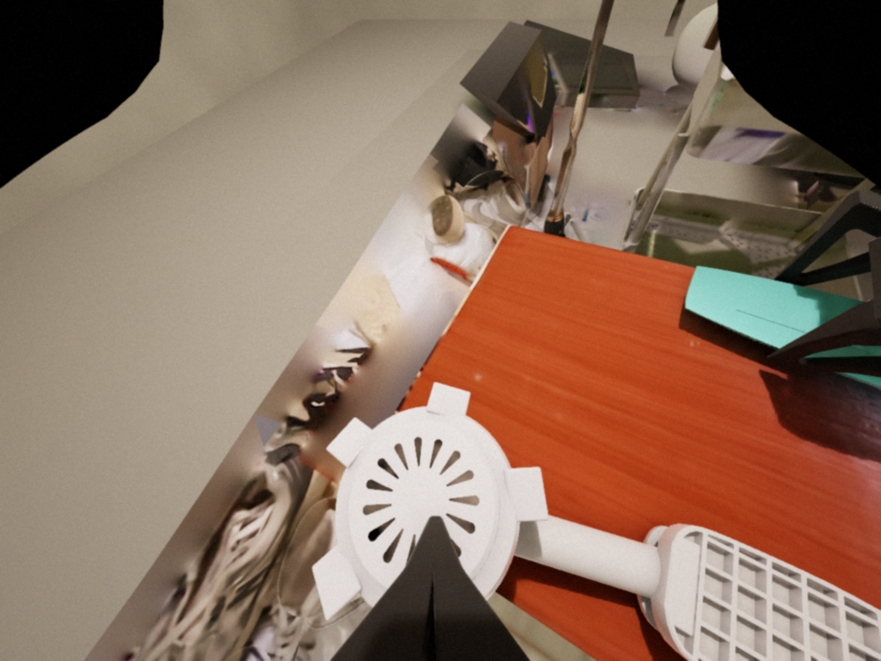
[request] Where does the point at (484, 588) sit laterally compared with the fingertips? Roughly is fine. Use a full sentence.
[reply] The lateral move that lines the hand up with the point at (484, 588) is 2 centimetres right.
[request] offset fingertips→the point at (747, 589), gripper frame, all three axes
Roughly is fine. Use a full sentence.
[reply] The TCP reaches the point at (747, 589) after a tool-frame translation of 16 centimetres right, 6 centimetres down and 3 centimetres forward.
[request] Determine, in the wrist camera frame, whether the TCP must shift up or down to point straight at the point at (764, 635). Use a full sentence.
[reply] In the camera picture, the vertical way to aim at the point at (764, 635) is down.
